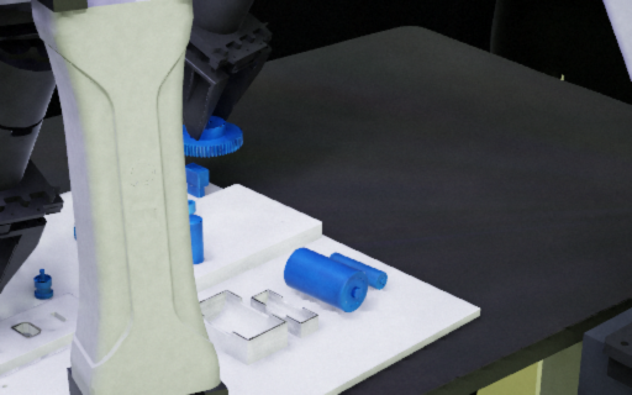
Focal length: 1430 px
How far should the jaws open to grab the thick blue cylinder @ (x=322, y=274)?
33 mm
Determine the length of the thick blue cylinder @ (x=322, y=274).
65 mm
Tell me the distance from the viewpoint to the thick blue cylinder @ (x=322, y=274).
1070 mm
